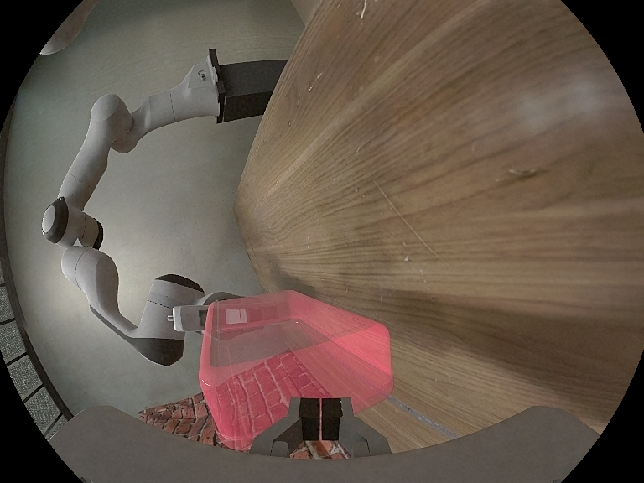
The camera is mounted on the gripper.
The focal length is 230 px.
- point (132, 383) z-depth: 30.7 inches
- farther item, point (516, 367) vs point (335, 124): point (335, 124)
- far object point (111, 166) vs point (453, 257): point (111, 166)
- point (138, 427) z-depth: 1.9 inches
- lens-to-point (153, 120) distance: 19.0 inches
